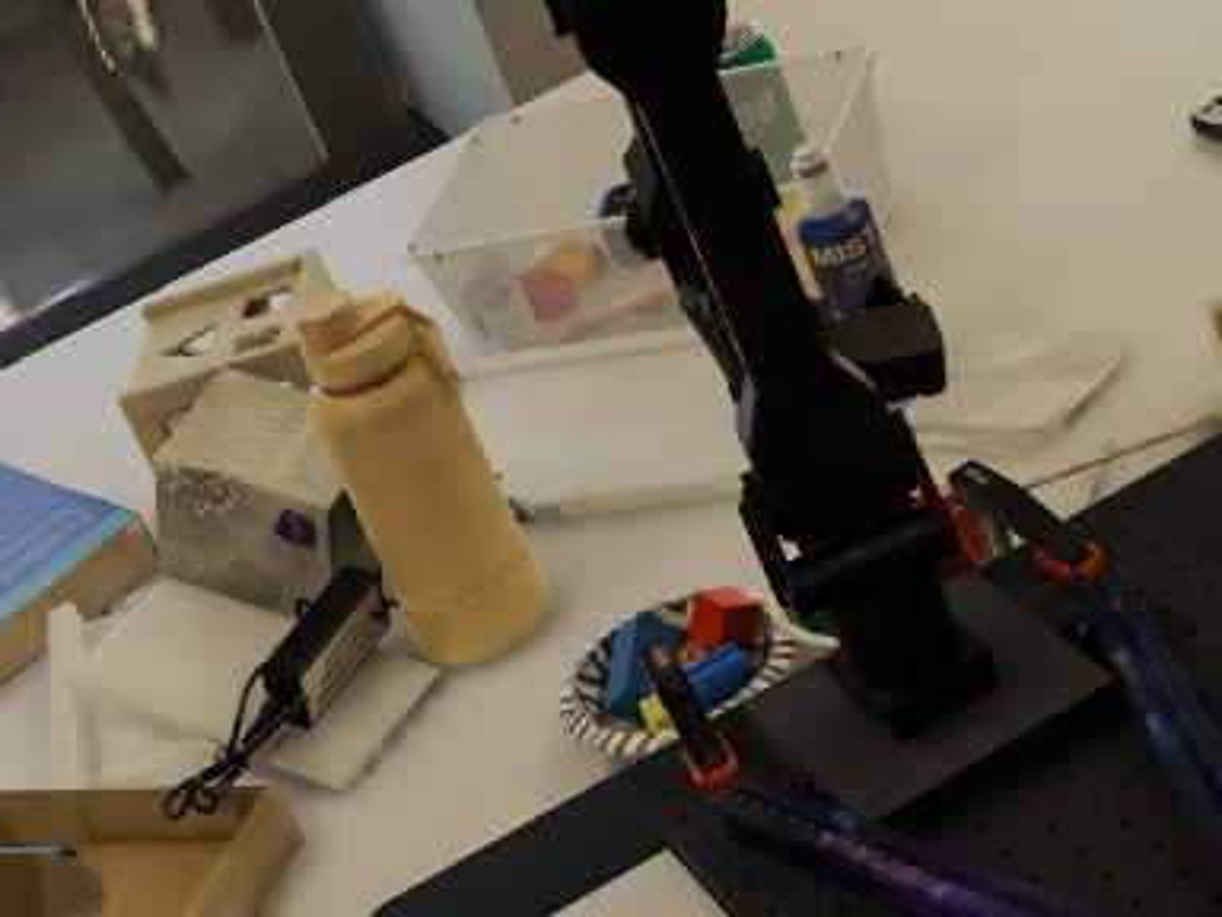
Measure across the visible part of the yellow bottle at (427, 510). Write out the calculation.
Actual span ~ 8.8 cm
Opposite edges: (369, 538), (495, 479)
Span in pixels = sqrt((495 - 369)**2 + (538 - 479)**2) = 139 px
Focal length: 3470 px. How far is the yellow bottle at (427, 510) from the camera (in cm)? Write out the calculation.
Distance = focal length * actual span / span in pixels = 3470 * 8.8 / 139 = 219.7 cm
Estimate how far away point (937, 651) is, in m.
1.659
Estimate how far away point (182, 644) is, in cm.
228.8
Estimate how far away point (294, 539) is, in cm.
228.2
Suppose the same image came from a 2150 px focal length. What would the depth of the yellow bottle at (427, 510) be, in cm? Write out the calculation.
Distance = focal length * actual span / span in pixels = 2150 * 8.8 / 139 = 136.1 cm
